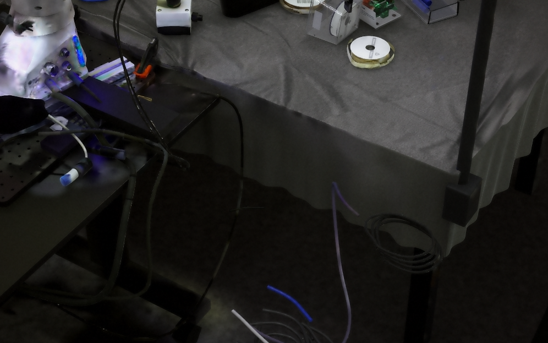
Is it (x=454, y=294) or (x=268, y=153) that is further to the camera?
(x=454, y=294)

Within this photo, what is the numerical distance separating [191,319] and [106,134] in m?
0.631

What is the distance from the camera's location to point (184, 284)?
2912 mm

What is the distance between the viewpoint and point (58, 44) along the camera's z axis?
2.185 m

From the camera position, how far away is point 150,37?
2469mm

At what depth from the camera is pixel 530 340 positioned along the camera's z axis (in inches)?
109.43

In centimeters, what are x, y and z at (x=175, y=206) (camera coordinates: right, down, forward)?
(-26.6, 9.3, 312.6)

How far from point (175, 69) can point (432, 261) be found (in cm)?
67.5

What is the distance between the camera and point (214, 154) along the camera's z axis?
2518 mm

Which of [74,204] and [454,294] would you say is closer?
[74,204]

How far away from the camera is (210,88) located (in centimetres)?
233.7

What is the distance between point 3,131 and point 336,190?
0.658m

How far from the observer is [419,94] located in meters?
2.325

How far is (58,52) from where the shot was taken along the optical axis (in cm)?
219.1

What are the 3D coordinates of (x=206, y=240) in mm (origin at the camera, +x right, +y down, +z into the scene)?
(-177, 181, 3028)

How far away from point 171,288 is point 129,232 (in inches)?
15.04

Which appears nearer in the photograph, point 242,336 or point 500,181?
point 500,181
